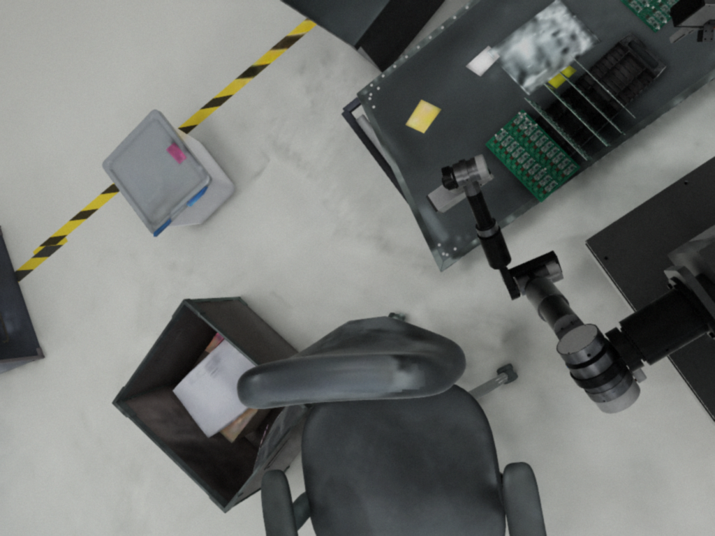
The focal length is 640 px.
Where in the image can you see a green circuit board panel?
[529, 161]

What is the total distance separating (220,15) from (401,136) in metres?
0.841

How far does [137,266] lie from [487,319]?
1.233 metres

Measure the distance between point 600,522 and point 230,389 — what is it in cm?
116.1

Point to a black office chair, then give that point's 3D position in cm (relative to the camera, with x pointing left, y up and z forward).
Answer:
(369,374), at (-2.1, -19.3, 116.6)

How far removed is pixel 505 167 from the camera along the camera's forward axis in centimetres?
177.7

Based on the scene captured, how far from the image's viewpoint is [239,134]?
2.183 m

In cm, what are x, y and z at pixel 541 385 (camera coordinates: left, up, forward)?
(-54.5, -34.8, 190.8)

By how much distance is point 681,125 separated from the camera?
180.4 cm

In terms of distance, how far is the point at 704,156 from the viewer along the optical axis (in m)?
1.788

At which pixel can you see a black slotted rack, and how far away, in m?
[635, 60], 1.668 m

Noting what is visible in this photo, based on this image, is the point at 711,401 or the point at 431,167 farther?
the point at 431,167

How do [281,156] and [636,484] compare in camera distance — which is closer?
[636,484]

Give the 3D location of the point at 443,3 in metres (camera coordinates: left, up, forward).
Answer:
(-0.266, 0.819, 1.991)

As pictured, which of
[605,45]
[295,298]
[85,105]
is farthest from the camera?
[85,105]

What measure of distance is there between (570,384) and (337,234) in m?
0.846

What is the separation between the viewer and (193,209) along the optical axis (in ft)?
6.726

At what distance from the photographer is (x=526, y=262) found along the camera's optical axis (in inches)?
60.14

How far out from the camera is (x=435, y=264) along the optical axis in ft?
6.550

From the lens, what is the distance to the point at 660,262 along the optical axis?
4.837ft

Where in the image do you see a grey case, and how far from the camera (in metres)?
(147,172), 1.984 metres
